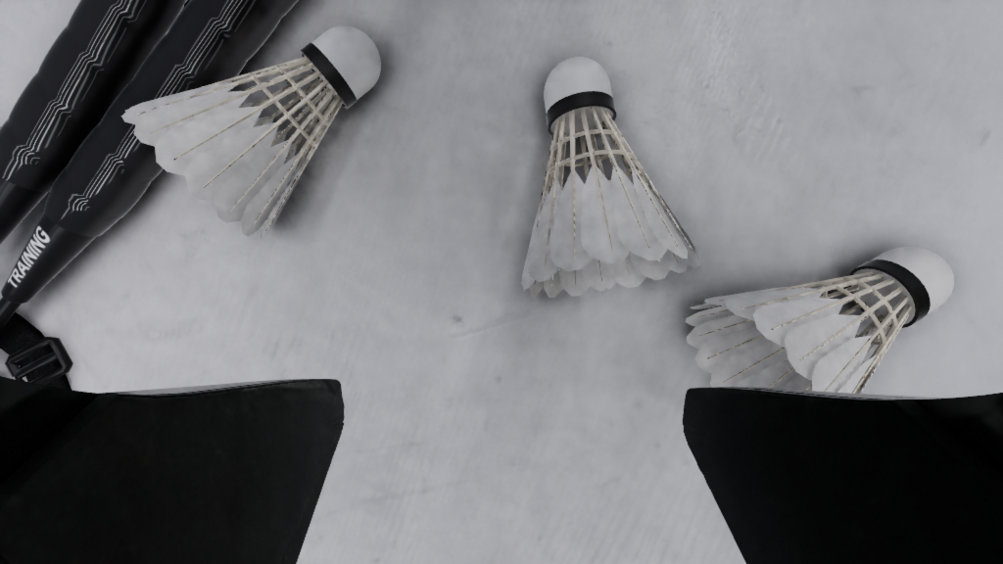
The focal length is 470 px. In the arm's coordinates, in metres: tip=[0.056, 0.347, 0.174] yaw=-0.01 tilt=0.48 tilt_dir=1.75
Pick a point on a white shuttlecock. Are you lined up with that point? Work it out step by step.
White shuttlecock: at (566, 253)
Where the gripper would land: (527, 314)
Error right in the image ≈ 0.015 m
Error up in the image ≈ 0.028 m
Image right, in the arm's axes = (cos(yaw), sin(yaw)) = (cos(-0.01), sin(-0.01)) = (1.000, -0.010)
Image up, in the arm's axes = (-sin(yaw), cos(yaw)) = (0.010, 1.000)
Move = error right * image right + error up * image up = 0.015 * (1.000, -0.010) + 0.028 * (0.010, 1.000) = (0.015, 0.028) m
Target = tip + move = (0.056, 0.347) + (0.015, 0.028) = (0.071, 0.375) m
Length of the move = sqrt(0.015^2 + 0.028^2) = 0.032 m
Lined up (within 0.02 m)? 0.032 >= 0.02, so no
